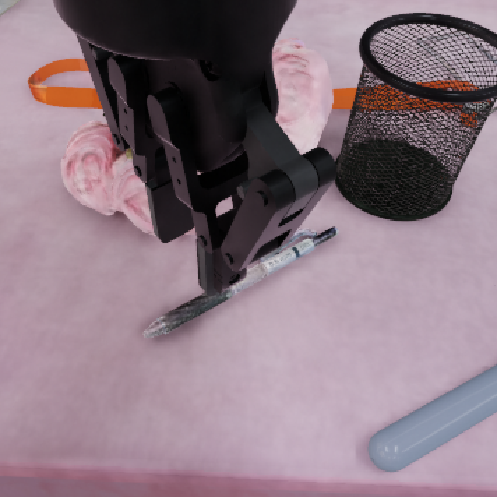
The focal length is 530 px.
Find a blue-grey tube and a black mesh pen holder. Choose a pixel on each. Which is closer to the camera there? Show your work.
Blue-grey tube: pixel (413, 430), depth ≈ 24.6 cm
Black mesh pen holder: pixel (381, 186), depth ≈ 37.0 cm
Compare the depths: 24.6 < 37.0
Closer to the camera: blue-grey tube
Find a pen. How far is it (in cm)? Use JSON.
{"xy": [162, 325], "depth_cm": 29.3}
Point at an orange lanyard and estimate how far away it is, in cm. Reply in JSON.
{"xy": [70, 99], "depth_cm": 42.0}
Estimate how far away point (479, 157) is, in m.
0.40
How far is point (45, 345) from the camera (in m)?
0.29
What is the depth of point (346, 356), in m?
0.29
